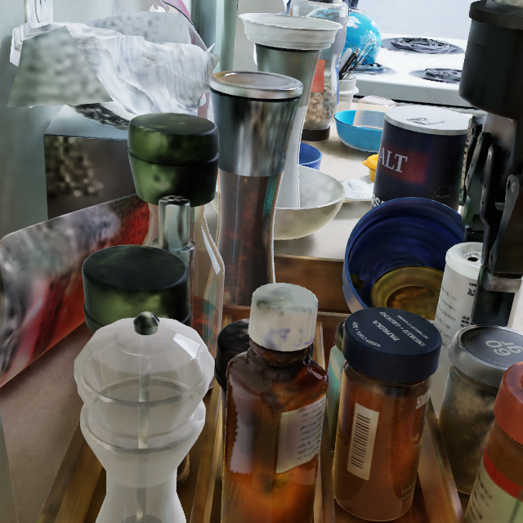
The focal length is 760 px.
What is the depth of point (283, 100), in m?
0.495
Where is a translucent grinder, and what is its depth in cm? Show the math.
Location: (122, 375)
Edge pixels: (80, 417), (204, 417)
Span in pixels = 204 - 80 = 124 px
Real span ≈ 5.3 cm
Depth = focal length · real span / span in pixels = 760 · 5.3 / 124 = 32.5 cm
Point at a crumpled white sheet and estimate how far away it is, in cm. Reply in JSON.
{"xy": [155, 76], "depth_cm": 61.8}
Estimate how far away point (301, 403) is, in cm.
32.9
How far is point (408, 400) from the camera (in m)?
0.377
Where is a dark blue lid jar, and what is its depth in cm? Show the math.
Location: (387, 385)
Edge pixels: (370, 520), (396, 308)
Span in pixels = √((396 - 370)² + (520 - 308)²) = 214 px
Real span ≈ 11.3 cm
Depth = focal length · real span / span in pixels = 760 · 11.3 / 214 = 40.1 cm
